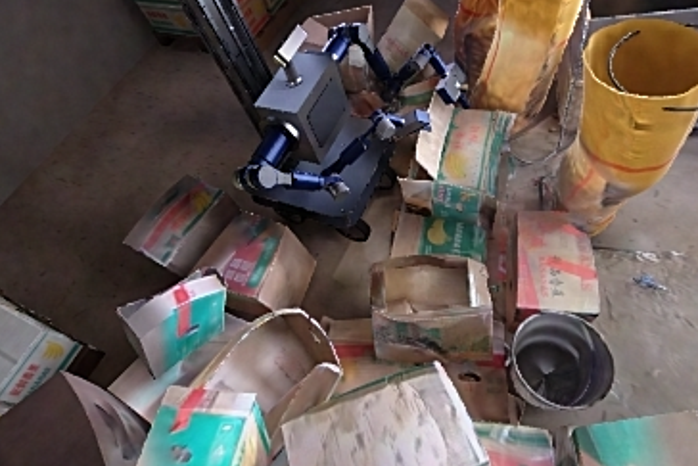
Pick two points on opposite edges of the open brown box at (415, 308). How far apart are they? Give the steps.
True span ≈ 39.2 cm
Opposite edges: (372, 308), (492, 308)
Apparent span = 492 − 372 = 120 px
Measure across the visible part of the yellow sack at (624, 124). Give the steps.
True span ≈ 31.8 cm
Opposite edges: (582, 103), (678, 151)
Apparent span = √((678 − 582)² + (151 − 103)²) = 107 px
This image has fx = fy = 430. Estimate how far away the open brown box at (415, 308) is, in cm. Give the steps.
Depth = focal length × true span ÷ apparent span = 430 × 39.2 ÷ 120 = 140.5 cm
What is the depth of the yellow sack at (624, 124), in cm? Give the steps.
Depth = focal length × true span ÷ apparent span = 430 × 31.8 ÷ 107 = 127.8 cm
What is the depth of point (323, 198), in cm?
176.8
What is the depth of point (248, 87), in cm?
155.8
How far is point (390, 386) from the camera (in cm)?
113.1
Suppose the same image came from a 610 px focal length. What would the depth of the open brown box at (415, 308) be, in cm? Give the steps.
Depth = focal length × true span ÷ apparent span = 610 × 39.2 ÷ 120 = 199.3 cm
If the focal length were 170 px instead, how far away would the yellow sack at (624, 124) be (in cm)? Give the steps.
Depth = focal length × true span ÷ apparent span = 170 × 31.8 ÷ 107 = 50.5 cm
